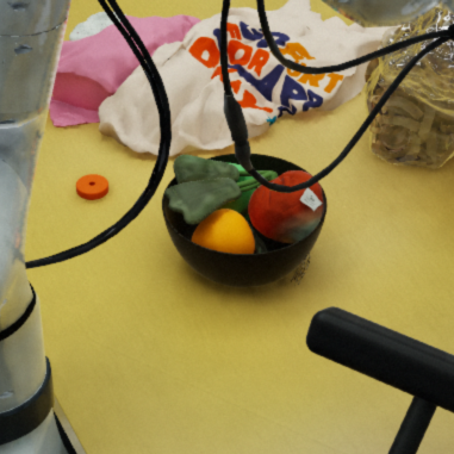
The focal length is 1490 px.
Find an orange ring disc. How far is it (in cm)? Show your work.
Location: (84, 188)
Endpoints: (76, 187), (108, 187)
Size in pixels = 108 − 76 = 32 px
Real size ≈ 3.5 cm
Depth = focal length × real size / size in pixels = 1490 × 3.5 / 32 = 163.0 cm
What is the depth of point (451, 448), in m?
1.36
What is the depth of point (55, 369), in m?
1.45
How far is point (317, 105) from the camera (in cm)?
174.0
